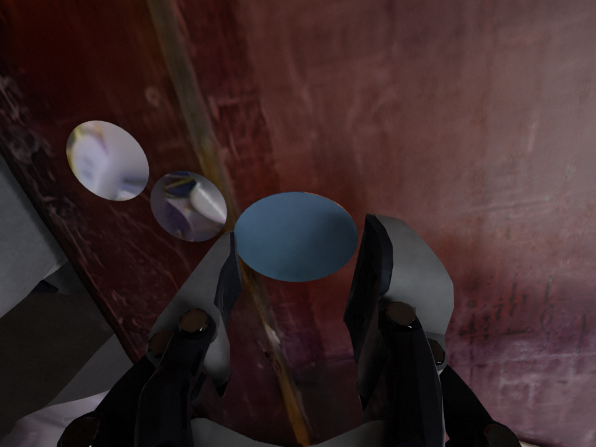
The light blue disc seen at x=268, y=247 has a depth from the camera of 0.132 metres.
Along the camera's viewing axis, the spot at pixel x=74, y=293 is 0.742 metres out.
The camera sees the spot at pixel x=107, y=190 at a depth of 0.205 metres.
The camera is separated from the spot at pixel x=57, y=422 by 0.514 metres.
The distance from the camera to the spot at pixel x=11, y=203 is 0.277 metres.
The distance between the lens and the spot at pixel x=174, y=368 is 0.068 metres.
